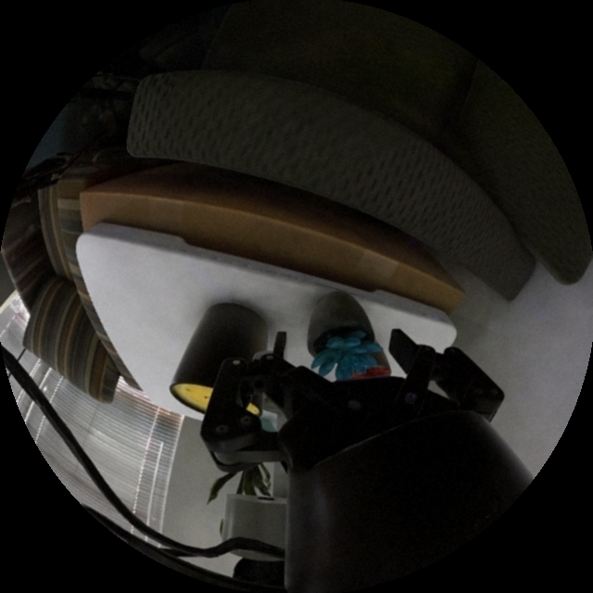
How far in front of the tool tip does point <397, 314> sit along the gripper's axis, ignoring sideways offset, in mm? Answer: 55
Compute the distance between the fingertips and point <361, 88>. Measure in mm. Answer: 408
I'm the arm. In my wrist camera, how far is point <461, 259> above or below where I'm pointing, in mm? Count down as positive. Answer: -67
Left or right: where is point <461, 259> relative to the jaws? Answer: right
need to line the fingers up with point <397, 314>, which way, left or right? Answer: right
